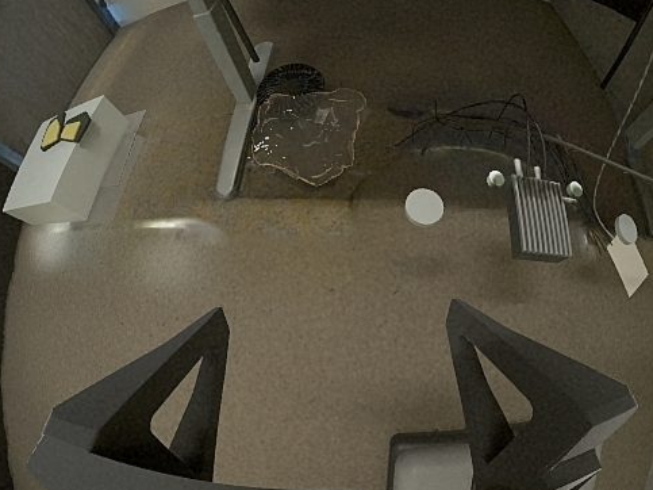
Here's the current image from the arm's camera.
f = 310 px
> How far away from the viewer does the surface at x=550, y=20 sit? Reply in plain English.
980 millimetres.
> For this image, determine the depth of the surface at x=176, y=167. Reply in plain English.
Roughly 890 millimetres.
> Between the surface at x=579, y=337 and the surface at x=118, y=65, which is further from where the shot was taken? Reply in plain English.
It's the surface at x=118, y=65.
